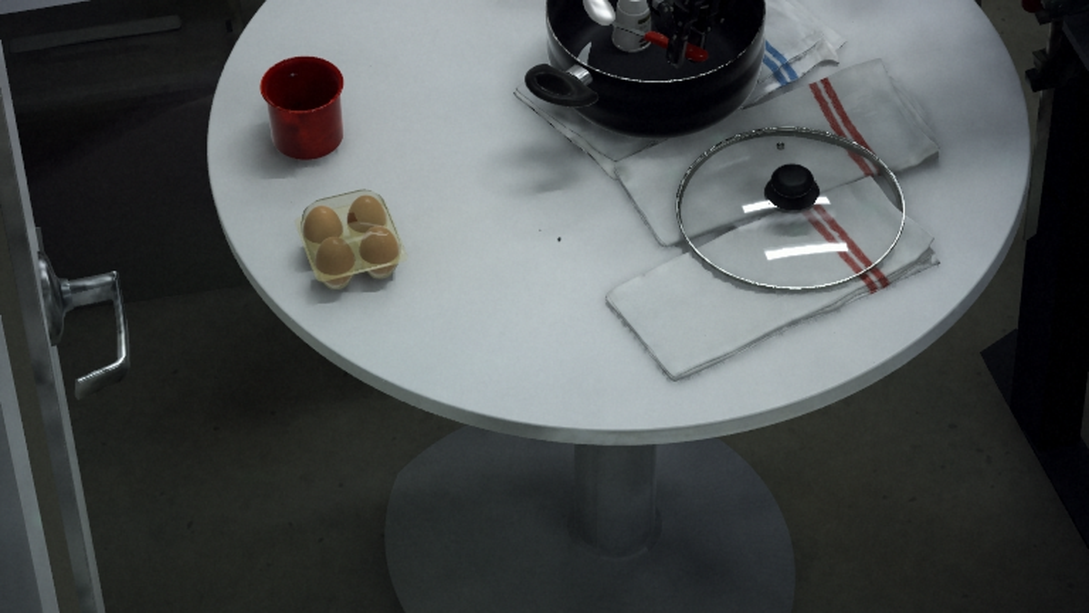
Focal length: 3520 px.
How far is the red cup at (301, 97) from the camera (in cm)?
382.5
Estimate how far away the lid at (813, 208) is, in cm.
375.0
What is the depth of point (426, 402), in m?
3.621
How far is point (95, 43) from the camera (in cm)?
447.0
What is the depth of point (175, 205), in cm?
455.8
